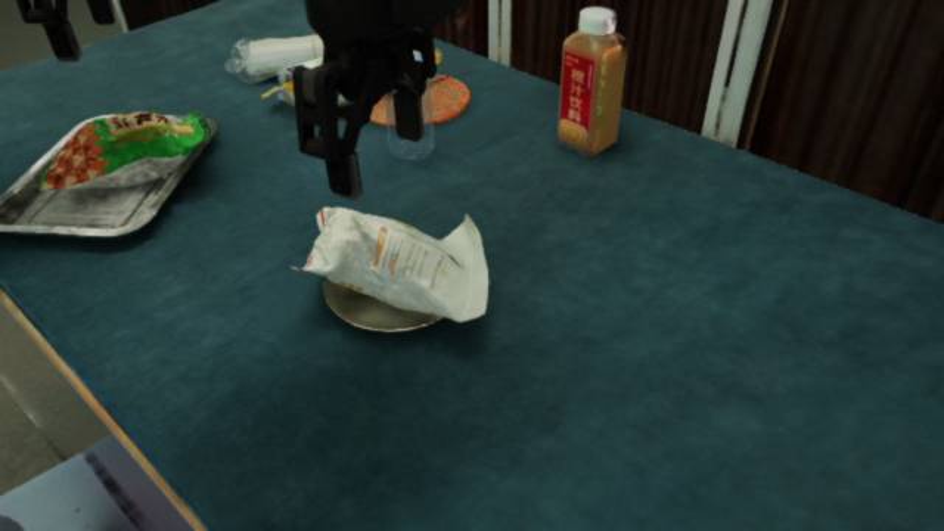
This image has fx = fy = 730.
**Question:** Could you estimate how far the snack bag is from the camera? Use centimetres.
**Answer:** 79.8 cm

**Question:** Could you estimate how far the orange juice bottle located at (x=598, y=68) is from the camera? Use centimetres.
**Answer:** 79.3 cm

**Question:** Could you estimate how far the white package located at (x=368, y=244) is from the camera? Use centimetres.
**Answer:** 62.9 cm

